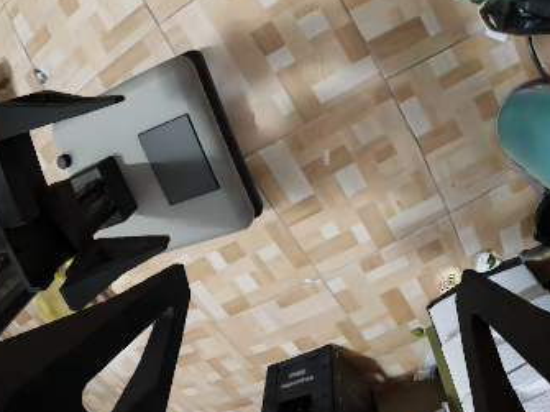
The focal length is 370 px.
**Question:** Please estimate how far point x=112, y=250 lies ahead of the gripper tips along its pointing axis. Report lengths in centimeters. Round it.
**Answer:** 10 centimeters

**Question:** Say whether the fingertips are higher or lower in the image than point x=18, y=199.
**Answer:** lower

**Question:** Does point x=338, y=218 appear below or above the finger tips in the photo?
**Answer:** above

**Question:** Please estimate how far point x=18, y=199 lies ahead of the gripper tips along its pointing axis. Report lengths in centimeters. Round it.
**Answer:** 5 centimeters

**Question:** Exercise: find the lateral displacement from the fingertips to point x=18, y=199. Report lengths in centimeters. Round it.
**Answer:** 18 centimeters left

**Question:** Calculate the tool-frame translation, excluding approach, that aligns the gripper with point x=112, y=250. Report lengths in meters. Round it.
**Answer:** 0.15 meters left / 0.07 meters down

